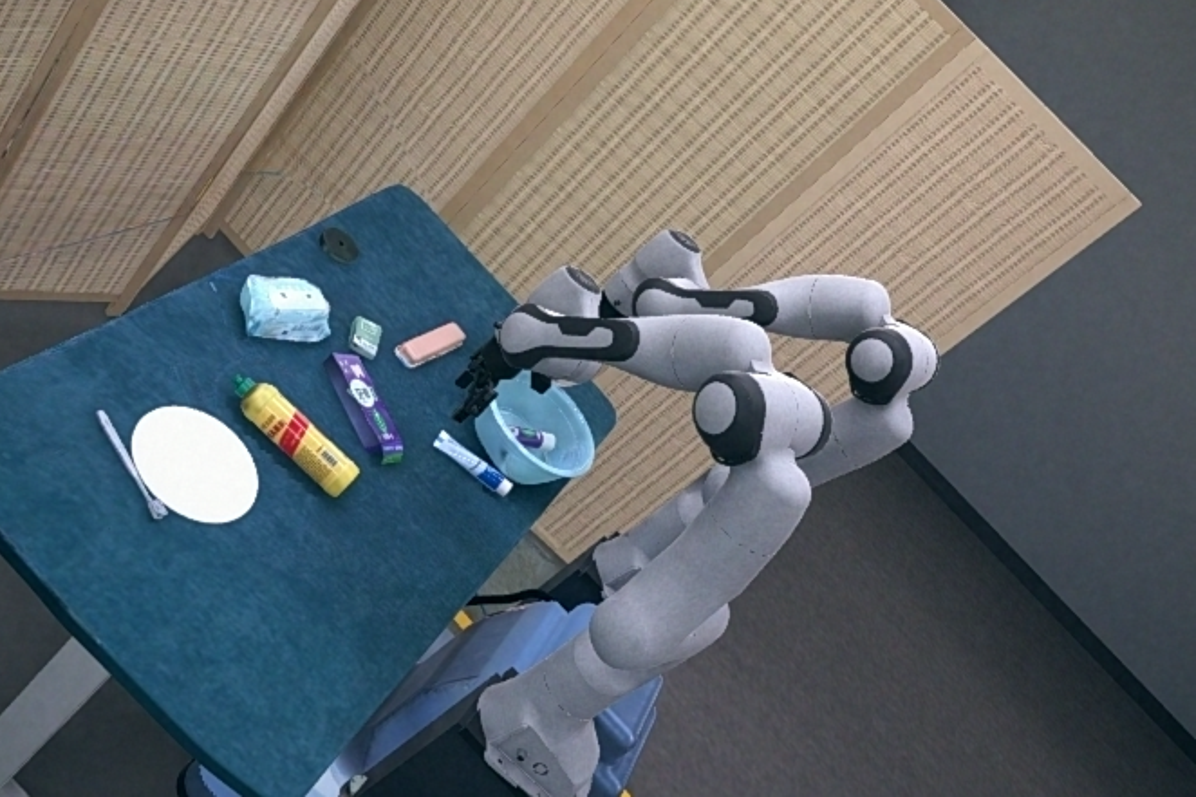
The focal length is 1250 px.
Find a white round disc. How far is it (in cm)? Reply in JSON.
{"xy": [167, 456], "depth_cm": 181.5}
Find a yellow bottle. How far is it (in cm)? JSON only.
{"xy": [309, 441], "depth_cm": 195.3}
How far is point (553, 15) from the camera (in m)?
2.827
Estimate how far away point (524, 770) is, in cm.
185.6
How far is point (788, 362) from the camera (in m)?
3.021
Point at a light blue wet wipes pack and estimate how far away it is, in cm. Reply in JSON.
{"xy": [302, 313], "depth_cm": 213.4}
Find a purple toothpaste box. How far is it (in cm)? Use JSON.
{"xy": [383, 434], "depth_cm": 211.3}
